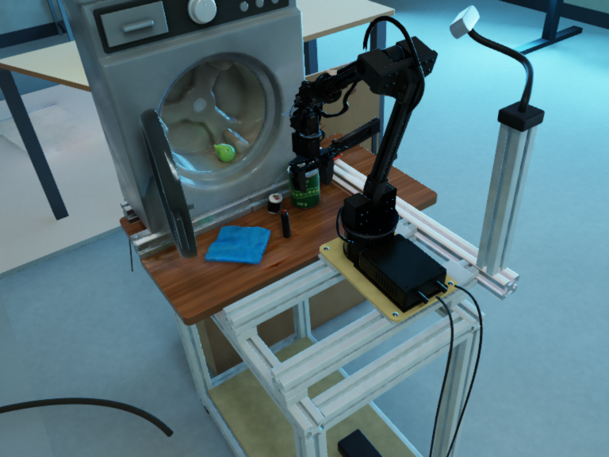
**Compute the depth of the blue cloth seen at (255, 243) in camera coordinates. (Unit: centimetres)**
110.6 cm

**does the camera sit more than 40 cm from the washing machine soap drawer seen at (132, 24)**
Yes

**Range to the grey washing machine door seen at (180, 230) (centimetres)?**
78.5 cm

**Need to know the nearer one: the surface at (223, 169) or the surface at (291, 323).**
The surface at (223, 169)

**What distance separates the surface at (214, 76) from the camera (centimetres)?**
112.5 cm

